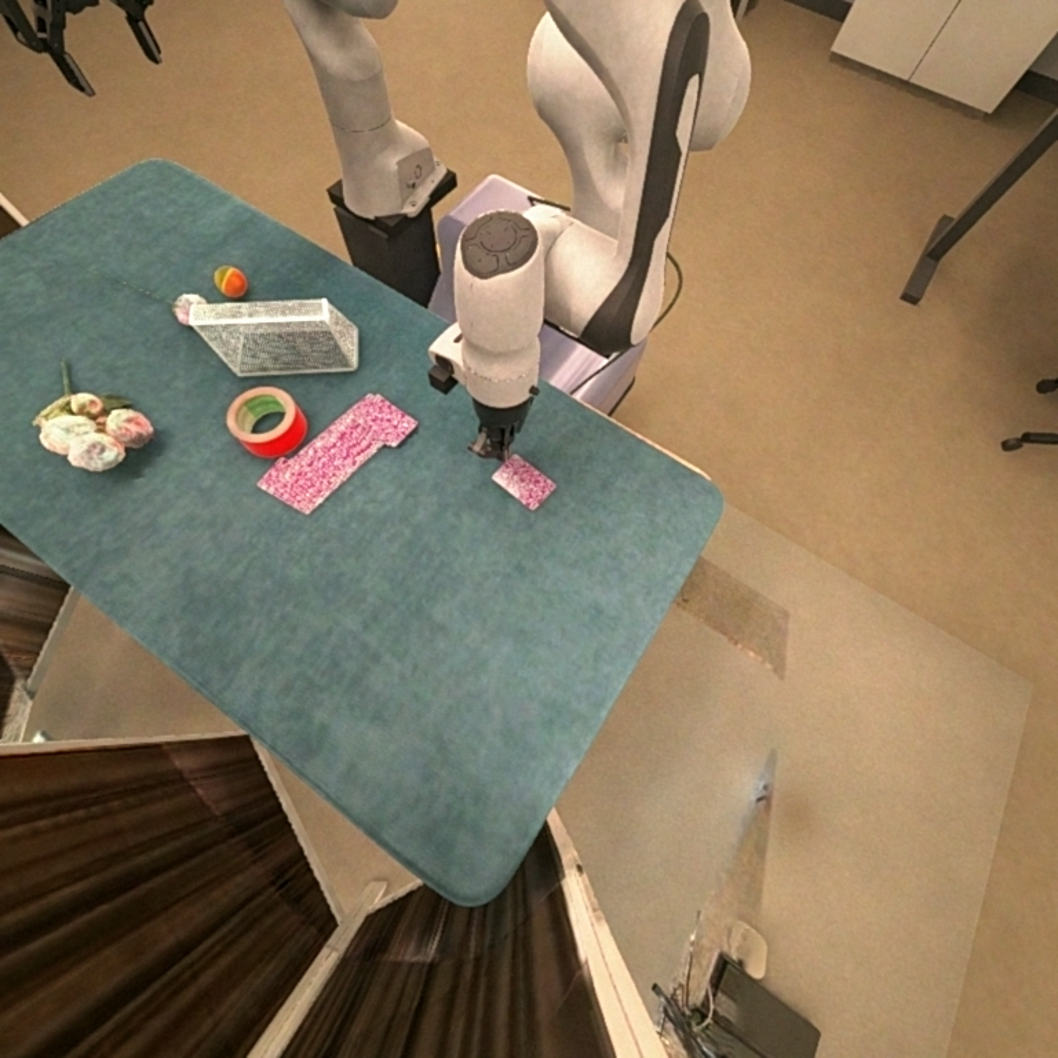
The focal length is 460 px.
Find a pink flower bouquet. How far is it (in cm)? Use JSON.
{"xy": [87, 444], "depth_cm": 63.3}
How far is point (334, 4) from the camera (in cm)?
63.8
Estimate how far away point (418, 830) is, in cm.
56.4
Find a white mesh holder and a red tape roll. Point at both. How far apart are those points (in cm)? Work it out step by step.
White mesh holder: at (227, 309), depth: about 68.2 cm
Red tape roll: at (266, 398), depth: about 73.3 cm
Gap in the image plane: about 12.1 cm
Depth gap = 73.3 - 68.2 = 5.1 cm
Total distance = sqrt(gap in the image plane^2 + depth gap^2) = sqrt(12.1^2 + 5.1^2) = 13.1 cm
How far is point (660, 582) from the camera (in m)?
0.692
